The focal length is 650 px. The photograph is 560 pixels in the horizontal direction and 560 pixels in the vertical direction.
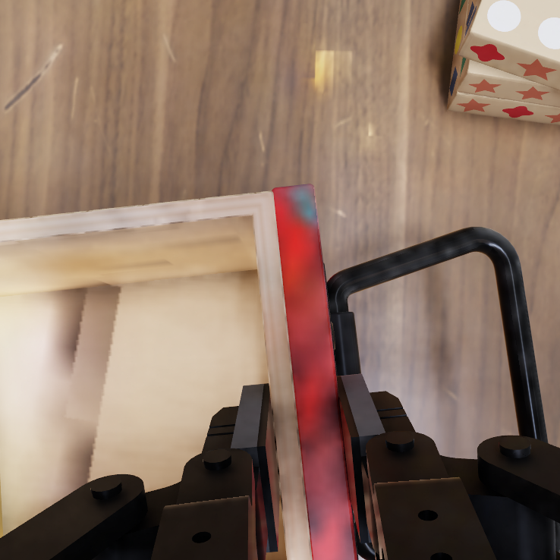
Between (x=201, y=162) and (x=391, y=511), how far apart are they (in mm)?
220

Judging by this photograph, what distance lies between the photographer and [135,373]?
0.228 metres

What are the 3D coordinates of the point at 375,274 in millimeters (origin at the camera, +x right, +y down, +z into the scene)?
(28, -2, 190)

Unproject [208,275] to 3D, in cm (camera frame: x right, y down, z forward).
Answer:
(-2.6, -0.2, 23.2)

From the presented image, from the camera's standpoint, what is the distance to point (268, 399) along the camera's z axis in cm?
14.3

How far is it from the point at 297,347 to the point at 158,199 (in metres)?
0.156

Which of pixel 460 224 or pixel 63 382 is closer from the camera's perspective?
pixel 63 382

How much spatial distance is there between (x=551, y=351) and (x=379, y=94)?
13.2 centimetres

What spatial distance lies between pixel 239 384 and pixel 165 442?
0.032m

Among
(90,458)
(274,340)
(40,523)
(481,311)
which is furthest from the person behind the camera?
(481,311)

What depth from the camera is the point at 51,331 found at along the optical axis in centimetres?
23.1

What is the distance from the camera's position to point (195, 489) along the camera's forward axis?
0.346ft

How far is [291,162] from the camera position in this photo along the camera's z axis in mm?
281

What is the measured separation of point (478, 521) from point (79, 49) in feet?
0.896

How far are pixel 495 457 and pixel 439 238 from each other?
0.324ft

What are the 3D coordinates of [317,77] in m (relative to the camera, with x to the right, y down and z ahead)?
(0.017, -0.089, 0.285)

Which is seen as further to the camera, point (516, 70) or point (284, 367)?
point (516, 70)

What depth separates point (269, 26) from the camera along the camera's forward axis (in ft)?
0.946

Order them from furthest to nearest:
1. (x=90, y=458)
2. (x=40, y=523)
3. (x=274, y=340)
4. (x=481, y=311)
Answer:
1. (x=481, y=311)
2. (x=90, y=458)
3. (x=274, y=340)
4. (x=40, y=523)

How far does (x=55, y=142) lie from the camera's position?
28.5 centimetres

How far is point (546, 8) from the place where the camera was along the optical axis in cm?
22.7

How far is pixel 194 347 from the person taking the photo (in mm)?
229

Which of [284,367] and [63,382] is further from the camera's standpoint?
[63,382]
